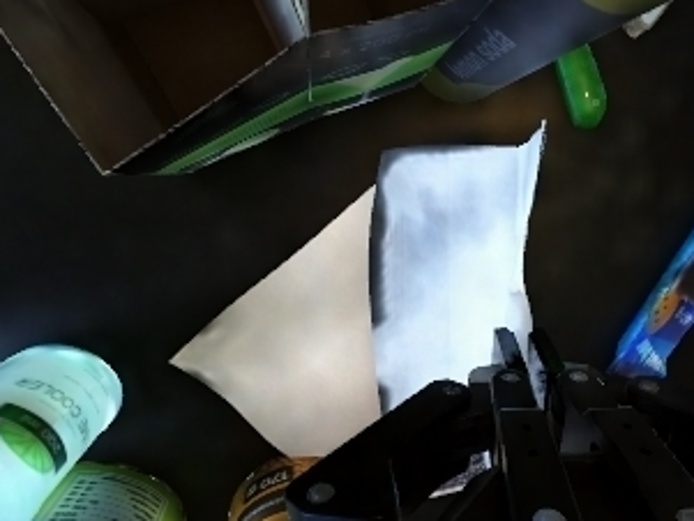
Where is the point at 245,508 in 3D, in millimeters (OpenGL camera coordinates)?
(-50, -136, -218)

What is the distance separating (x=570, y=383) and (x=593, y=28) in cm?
9.7

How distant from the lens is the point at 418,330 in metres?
0.230

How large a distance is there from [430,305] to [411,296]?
0.54 inches

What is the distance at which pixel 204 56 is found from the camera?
8.88 inches

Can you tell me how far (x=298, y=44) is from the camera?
0.121 meters

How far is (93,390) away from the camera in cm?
21.3

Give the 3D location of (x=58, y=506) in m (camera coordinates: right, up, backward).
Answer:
(-0.125, -0.117, -0.205)

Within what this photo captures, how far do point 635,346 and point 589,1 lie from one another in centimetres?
22.4

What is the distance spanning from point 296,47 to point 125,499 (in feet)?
0.717

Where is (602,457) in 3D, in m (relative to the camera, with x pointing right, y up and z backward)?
(0.059, -0.045, -0.079)

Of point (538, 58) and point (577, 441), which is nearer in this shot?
point (577, 441)

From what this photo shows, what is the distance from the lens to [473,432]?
0.111 meters

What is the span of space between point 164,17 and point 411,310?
0.517ft

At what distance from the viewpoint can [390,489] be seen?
0.077m

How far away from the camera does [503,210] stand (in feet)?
0.734

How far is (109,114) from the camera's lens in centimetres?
15.4

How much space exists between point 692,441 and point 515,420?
0.056 metres

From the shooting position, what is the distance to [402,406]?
0.107 metres
